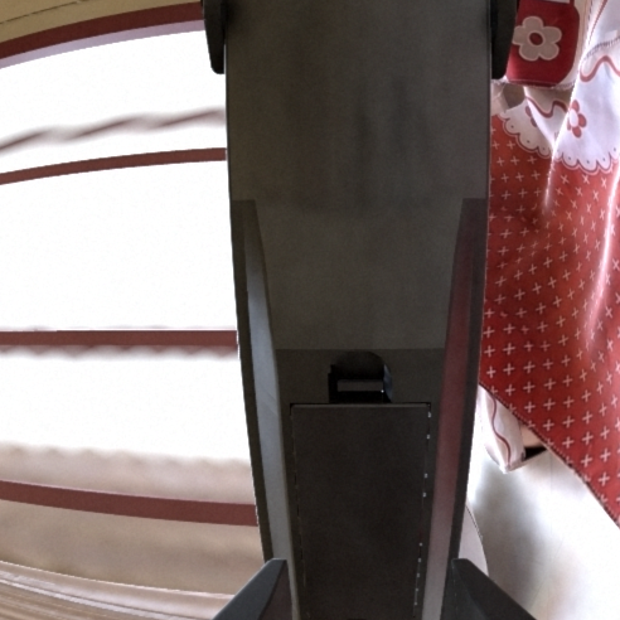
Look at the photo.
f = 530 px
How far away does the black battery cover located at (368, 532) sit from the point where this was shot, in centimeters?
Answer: 9.7cm
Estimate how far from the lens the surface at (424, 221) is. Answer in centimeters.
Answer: 8.9cm
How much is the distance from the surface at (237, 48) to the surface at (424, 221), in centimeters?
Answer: 4.6cm
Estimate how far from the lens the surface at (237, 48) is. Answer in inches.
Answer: 3.4in
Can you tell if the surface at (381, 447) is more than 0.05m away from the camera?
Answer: yep
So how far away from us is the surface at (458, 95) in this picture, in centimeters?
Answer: 8.5cm
